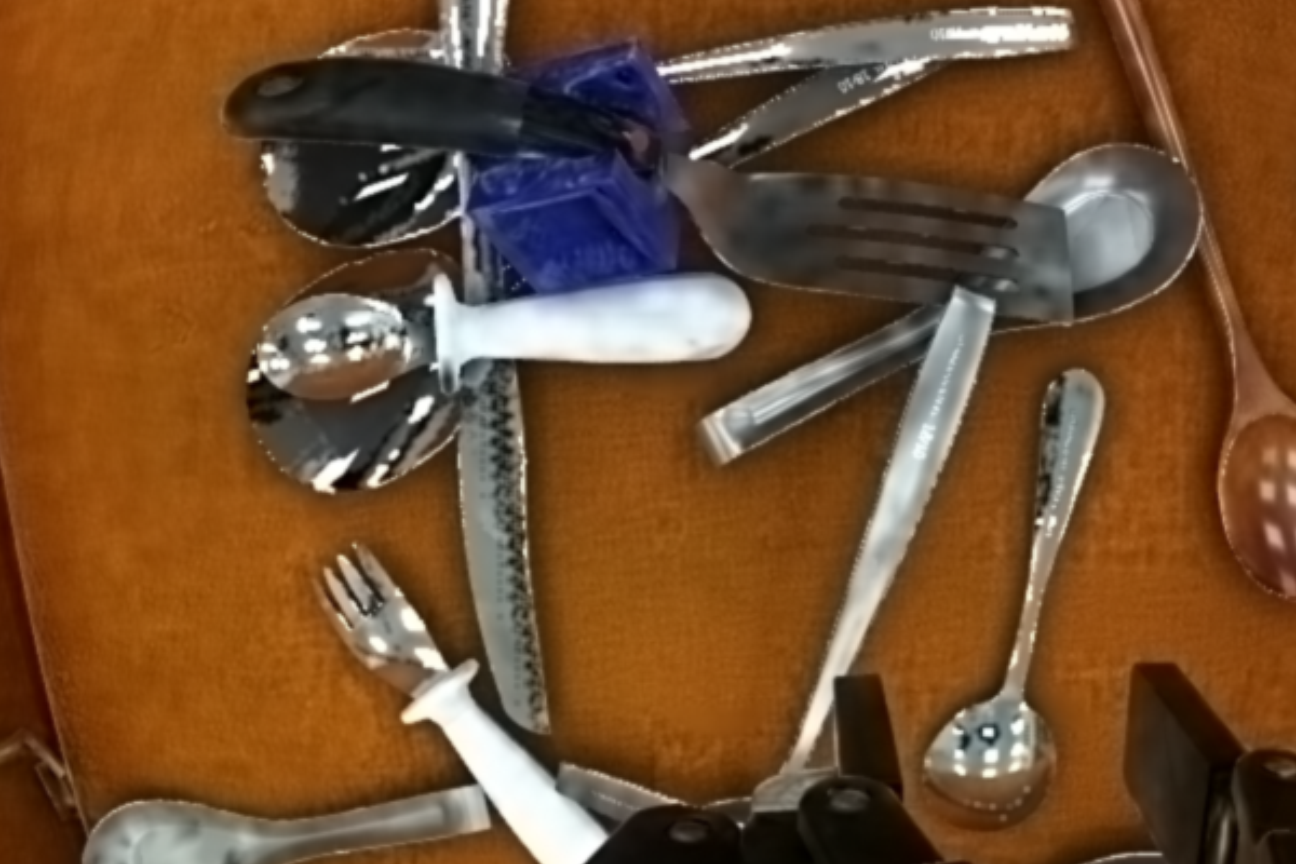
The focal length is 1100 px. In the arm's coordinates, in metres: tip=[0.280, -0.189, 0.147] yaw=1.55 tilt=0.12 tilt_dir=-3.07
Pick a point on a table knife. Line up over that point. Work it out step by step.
Table knife: pixel (497, 543)
Going straight down, the gripper lands at: (910, 561)
Offset right in the image ≈ -0.118 m
Offset up in the image ≈ 0.012 m
Image right, in the arm's axes = (cos(yaw), sin(yaw)) = (cos(1.55), sin(1.55)) = (0.021, 1.000)
Image up, in the arm's axes = (-sin(yaw), cos(yaw)) = (-1.000, 0.021)
Move = offset right × image right + offset up × image up = -0.118 × (0.021, 1.000) + 0.012 × (-1.000, 0.021) = (-0.014, -0.118) m
Goal = tip + move = (0.280, -0.189) + (-0.014, -0.118) = (0.266, -0.307) m
Length of the move = √((-0.014)² + (-0.118)²) = 0.119 m
Lined up to begin with (within 0.02 m)? 0.119 ≥ 0.02, so no
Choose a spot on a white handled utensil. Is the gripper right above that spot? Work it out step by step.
White handled utensil: pixel (322, 331)
Going straight down, the gripper lands at: (910, 561)
Offset right in the image ≈ -0.153 m
Offset up in the image ≈ 0.073 m
Image right, in the arm's axes = (cos(yaw), sin(yaw)) = (cos(1.55), sin(1.55)) = (0.021, 1.000)
Image up, in the arm's axes = (-sin(yaw), cos(yaw)) = (-1.000, 0.021)
Move = offset right × image right + offset up × image up = -0.153 × (0.021, 1.000) + 0.073 × (-1.000, 0.021) = (-0.076, -0.151) m
Goal = tip + move = (0.280, -0.189) + (-0.076, -0.151) = (0.204, -0.340) m
Length of the move = √((-0.076)² + (-0.151)²) = 0.169 m
Lined up (within 0.02 m)? 0.169 ≥ 0.02, so no
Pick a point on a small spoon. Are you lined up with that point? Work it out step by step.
Small spoon: pixel (983, 793)
Going straight down, the gripper lands at: (910, 561)
Offset right in the image ≈ 0.021 m
Offset up in the image ≈ -0.072 m
Image right, in the arm's axes = (cos(yaw), sin(yaw)) = (cos(1.55), sin(1.55)) = (0.021, 1.000)
Image up, in the arm's axes = (-sin(yaw), cos(yaw)) = (-1.000, 0.021)
Move = offset right × image right + offset up × image up = 0.021 × (0.021, 1.000) + (-0.072) × (-1.000, 0.021) = (0.072, 0.019) m
Goal = tip + move = (0.280, -0.189) + (0.072, 0.019) = (0.352, -0.170) m
Length of the move = √(0.072² + 0.019²) = 0.074 m
Lined up (within 0.02 m)? 0.074 ≥ 0.02, so no
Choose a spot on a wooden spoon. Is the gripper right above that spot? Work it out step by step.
Wooden spoon: pixel (1286, 532)
Going straight down, the gripper lands at: (910, 561)
Offset right in the image ≈ 0.116 m
Offset up in the image ≈ 0.007 m
Image right, in the arm's axes = (cos(yaw), sin(yaw)) = (cos(1.55), sin(1.55)) = (0.021, 1.000)
Image up, in the arm's axes = (-sin(yaw), cos(yaw)) = (-1.000, 0.021)
Move = offset right × image right + offset up × image up = 0.116 × (0.021, 1.000) + 0.007 × (-1.000, 0.021) = (-0.005, 0.116) m
Goal = tip + move = (0.280, -0.189) + (-0.005, 0.116) = (0.275, -0.073) m
Length of the move = √((-0.005)² + 0.116²) = 0.116 m
Lined up (within 0.02 m)? 0.116 ≥ 0.02, so no
